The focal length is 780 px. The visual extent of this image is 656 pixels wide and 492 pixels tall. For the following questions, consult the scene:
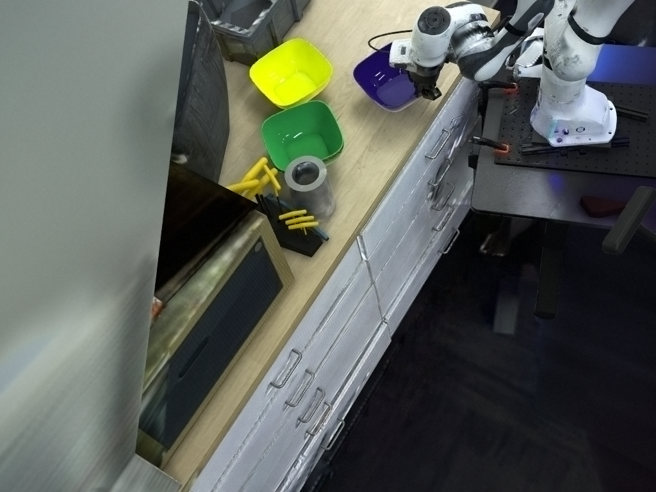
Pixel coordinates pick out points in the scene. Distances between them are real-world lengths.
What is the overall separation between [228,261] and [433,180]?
3.063ft

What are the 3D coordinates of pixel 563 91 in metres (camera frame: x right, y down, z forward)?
(0.588, -0.385, 1.961)

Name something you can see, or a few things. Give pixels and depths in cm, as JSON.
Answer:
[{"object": "drawer", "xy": [276, 416], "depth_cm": 208.0}, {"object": "yellow bowl", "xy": [280, 78], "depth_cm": 226.3}, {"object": "green bowl", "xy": [288, 138], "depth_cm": 213.9}, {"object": "grey cylinder", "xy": [306, 188], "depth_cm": 189.9}]

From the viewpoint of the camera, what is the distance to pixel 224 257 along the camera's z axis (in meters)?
1.651

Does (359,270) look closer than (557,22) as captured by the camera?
No

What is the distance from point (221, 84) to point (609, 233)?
109.6 centimetres

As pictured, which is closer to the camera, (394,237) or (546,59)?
(546,59)

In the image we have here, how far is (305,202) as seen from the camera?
1943 millimetres

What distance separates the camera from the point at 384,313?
2.528 m

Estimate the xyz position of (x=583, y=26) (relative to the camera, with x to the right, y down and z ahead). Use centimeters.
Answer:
(57.0, -48.9, 174.9)

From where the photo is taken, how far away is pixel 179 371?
1651 millimetres

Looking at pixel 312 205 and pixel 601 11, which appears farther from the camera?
pixel 312 205

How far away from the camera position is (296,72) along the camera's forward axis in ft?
7.463

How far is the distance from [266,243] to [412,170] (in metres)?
0.608

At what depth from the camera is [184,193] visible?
1739mm

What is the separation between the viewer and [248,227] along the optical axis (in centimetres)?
167.7

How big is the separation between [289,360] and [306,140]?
1.956ft

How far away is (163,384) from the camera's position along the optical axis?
5.289 feet
